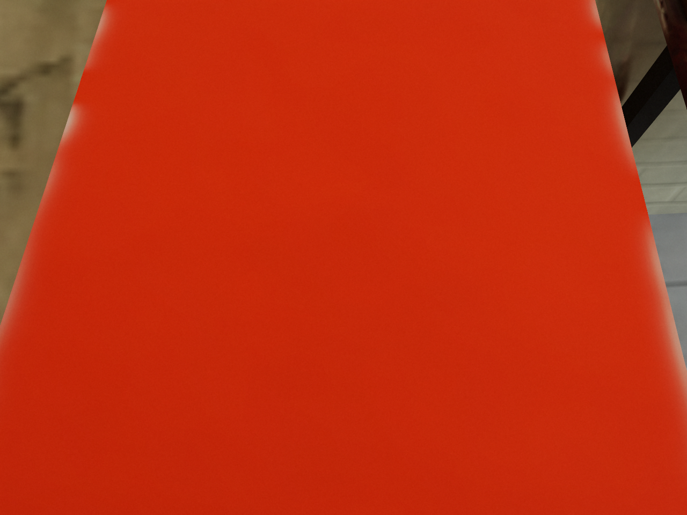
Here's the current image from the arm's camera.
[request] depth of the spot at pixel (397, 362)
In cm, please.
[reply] The depth is 6 cm.
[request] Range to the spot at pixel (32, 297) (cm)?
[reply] The depth is 7 cm.
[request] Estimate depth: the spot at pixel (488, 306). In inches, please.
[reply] The spot at pixel (488, 306) sits about 3 in away.
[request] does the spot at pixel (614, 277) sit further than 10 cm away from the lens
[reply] No
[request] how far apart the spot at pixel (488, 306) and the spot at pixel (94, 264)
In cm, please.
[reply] roughly 4 cm
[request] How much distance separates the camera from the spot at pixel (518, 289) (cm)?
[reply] Maybe 7 cm.
